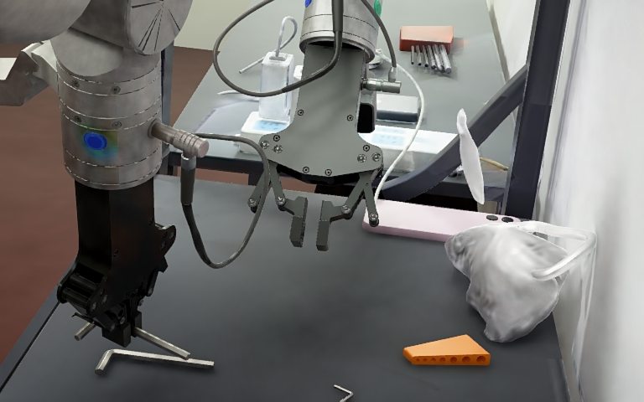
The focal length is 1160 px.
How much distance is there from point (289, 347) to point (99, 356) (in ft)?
0.463

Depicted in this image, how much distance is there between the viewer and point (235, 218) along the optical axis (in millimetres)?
1099

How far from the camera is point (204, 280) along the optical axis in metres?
0.966

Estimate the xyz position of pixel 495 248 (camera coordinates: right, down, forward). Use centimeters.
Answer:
(14.0, 3.8, 93.7)

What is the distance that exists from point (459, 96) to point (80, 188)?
0.940 metres

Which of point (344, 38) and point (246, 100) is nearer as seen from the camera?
point (344, 38)

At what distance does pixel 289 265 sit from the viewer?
1.010 meters

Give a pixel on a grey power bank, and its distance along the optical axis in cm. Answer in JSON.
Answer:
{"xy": [404, 105], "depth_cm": 143.8}

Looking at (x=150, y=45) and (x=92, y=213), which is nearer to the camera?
(x=150, y=45)

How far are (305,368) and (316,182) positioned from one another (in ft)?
0.447

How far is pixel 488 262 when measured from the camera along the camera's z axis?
3.066 feet

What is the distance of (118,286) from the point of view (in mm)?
715

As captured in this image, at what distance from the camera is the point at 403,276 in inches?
39.78

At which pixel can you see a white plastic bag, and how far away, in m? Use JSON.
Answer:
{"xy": [516, 266], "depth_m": 0.920}

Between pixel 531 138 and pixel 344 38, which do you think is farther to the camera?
pixel 531 138

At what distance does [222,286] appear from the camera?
3.147ft

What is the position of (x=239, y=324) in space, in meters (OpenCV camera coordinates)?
(-0.064, 0.096, 0.900)

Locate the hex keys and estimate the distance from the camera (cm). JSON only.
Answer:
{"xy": [411, 38], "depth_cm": 175.6}

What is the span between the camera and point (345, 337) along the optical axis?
89.6cm

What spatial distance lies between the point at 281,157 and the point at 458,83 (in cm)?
82.6

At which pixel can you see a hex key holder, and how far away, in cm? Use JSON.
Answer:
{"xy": [455, 350], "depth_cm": 87.3}
